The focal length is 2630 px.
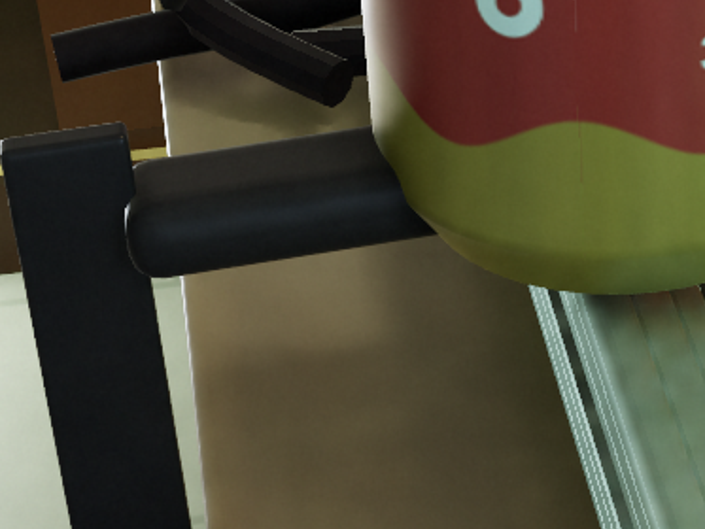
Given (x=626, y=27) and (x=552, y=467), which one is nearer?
(x=626, y=27)

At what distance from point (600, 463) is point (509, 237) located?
0.04 metres

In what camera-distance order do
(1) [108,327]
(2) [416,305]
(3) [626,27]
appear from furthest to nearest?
1. (2) [416,305]
2. (1) [108,327]
3. (3) [626,27]

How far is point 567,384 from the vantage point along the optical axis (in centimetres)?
36.5

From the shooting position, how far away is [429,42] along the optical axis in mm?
314

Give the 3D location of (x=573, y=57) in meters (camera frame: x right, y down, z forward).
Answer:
(0.026, -0.024, 0.304)

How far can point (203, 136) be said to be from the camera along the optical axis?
0.46 meters

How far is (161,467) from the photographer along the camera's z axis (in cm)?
35.7

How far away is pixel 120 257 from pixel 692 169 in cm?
7.6

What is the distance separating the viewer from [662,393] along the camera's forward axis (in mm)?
313

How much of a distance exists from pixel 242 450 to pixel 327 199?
5.8 cm

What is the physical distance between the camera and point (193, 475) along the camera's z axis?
175.7 centimetres

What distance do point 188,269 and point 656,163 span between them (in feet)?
0.20

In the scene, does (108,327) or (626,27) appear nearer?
(626,27)

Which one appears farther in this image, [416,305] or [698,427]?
[416,305]

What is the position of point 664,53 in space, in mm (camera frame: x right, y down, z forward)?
(36, -24, 303)

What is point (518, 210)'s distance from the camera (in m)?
0.32

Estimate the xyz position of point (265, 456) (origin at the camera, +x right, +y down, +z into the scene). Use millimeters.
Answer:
(-12, 27, 375)

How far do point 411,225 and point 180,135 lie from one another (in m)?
0.13

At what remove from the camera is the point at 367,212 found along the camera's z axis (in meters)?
0.33

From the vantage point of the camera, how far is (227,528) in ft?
1.19

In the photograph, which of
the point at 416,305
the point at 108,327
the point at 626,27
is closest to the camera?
the point at 626,27
